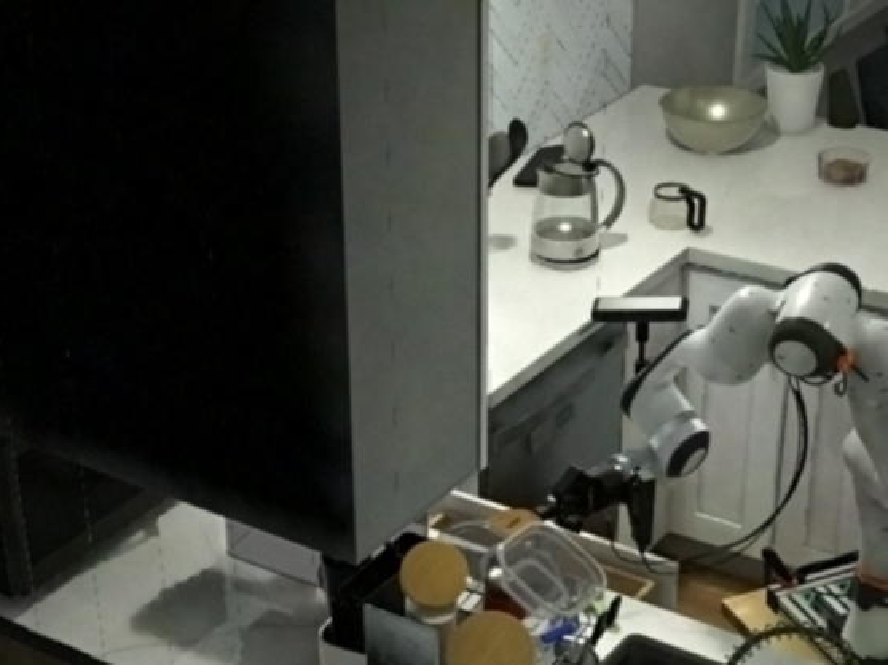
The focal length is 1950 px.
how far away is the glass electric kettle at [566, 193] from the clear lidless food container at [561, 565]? 1.52 m
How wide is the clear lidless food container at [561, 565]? 0.16 m
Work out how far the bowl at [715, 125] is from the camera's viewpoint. 4.90 m
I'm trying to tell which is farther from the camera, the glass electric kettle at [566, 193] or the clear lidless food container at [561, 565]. The glass electric kettle
